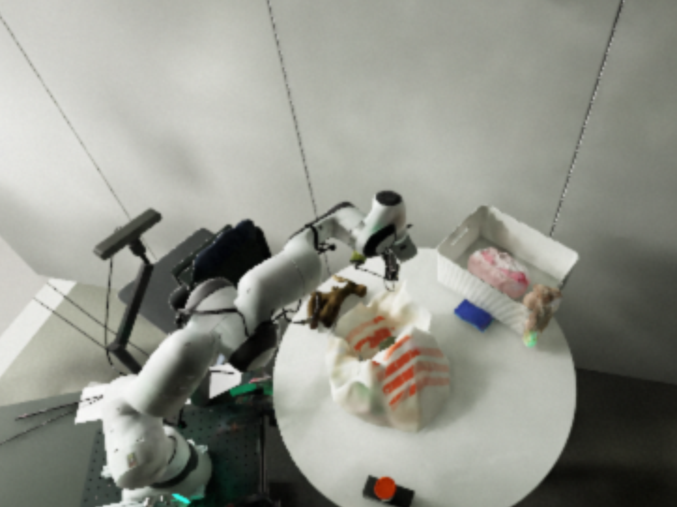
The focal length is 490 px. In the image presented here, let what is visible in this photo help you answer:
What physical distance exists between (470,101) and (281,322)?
184.2cm

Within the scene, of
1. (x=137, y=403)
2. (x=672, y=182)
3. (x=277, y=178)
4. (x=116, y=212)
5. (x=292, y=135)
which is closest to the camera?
(x=137, y=403)

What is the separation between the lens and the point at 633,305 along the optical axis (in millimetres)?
1980

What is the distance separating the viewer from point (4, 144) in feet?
7.990

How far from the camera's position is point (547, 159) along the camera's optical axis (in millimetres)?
1567

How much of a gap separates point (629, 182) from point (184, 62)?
157.3 cm

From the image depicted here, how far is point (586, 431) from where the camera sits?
7.448 ft

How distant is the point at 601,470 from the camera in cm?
214.9

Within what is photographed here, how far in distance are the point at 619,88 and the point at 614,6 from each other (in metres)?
0.244

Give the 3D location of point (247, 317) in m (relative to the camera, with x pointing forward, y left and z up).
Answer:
(1.044, 0.174, -0.128)

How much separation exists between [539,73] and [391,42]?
0.450 meters

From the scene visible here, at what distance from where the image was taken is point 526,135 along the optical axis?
152.4 cm

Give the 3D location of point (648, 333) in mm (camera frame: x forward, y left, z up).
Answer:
(2092, -1457, -377)

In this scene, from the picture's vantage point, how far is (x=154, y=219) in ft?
4.416

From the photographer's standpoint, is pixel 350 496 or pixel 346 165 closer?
pixel 350 496

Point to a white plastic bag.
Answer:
[404,371]

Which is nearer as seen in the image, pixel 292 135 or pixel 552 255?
pixel 552 255

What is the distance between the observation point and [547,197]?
168.6 cm

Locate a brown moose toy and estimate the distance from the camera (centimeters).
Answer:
[333,302], 158.5 centimeters

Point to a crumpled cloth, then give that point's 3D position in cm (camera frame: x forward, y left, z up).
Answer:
[541,300], at (135.1, -59.8, -13.5)
